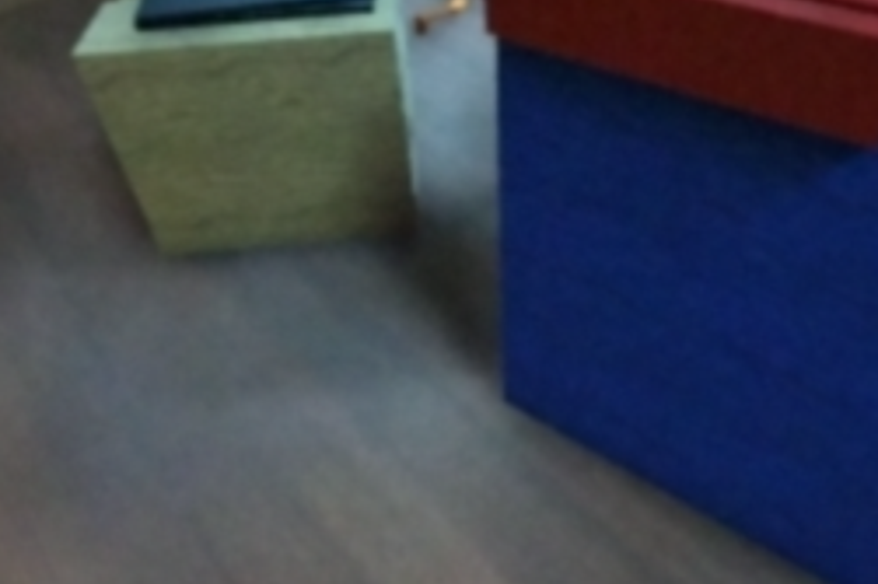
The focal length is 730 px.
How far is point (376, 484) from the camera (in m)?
0.357
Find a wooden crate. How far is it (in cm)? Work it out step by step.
Position in the image: (187, 96)
Endpoints: (94, 104), (408, 76)
Apparent span = √((408 − 94)² + (104 − 76)²) = 315 px
Actual span ≈ 17.4 cm
Distance = focal length × actual span / apparent span = 730 × 17.4 / 315 = 40.3 cm
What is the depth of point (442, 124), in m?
0.582
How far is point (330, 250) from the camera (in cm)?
48.1
